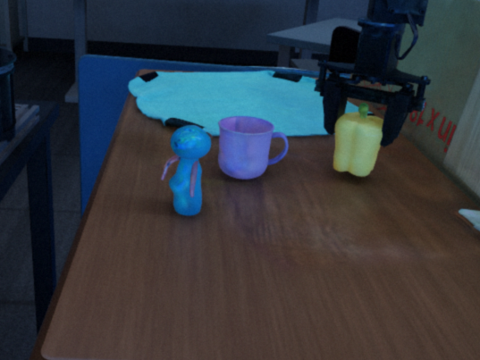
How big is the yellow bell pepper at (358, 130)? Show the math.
True span ≈ 6.7 cm
Opposite edges: (356, 175), (360, 103)
Span in pixels = sqrt((360 - 356)^2 + (175 - 103)^2) = 72 px
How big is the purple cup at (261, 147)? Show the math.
True span ≈ 6.4 cm
Opposite edges: (218, 147), (287, 147)
Span in pixels = 287 - 218 = 69 px
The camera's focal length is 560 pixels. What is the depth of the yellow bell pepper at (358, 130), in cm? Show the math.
Distance from the camera = focal length * true span / span in pixels = 560 * 6.7 / 72 = 52.1 cm
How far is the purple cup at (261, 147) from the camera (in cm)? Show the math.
Distance from the camera = focal length * true span / span in pixels = 560 * 6.4 / 69 = 51.9 cm
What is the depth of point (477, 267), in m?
0.406
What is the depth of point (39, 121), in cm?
69.8
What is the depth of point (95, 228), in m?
0.423
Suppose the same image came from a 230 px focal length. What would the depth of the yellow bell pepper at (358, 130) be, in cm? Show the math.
Distance from the camera = focal length * true span / span in pixels = 230 * 6.7 / 72 = 21.4 cm
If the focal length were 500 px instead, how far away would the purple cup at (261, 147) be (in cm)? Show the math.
Distance from the camera = focal length * true span / span in pixels = 500 * 6.4 / 69 = 46.4 cm
